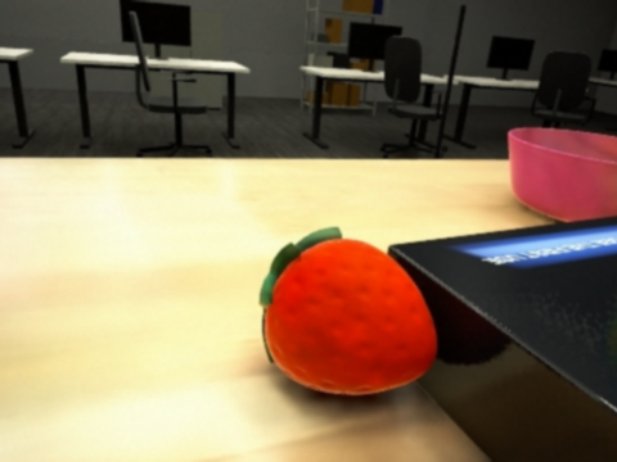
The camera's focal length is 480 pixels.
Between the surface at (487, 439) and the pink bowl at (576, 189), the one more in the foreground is the surface at (487, 439).
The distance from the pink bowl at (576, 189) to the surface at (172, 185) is 9.8 inches.
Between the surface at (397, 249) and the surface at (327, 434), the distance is 2.3 inches.
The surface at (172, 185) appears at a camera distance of 12.2 inches.
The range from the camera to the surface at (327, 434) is 5.0 inches.
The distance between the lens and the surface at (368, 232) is 10.4 inches.
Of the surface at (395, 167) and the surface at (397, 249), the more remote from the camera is the surface at (395, 167).
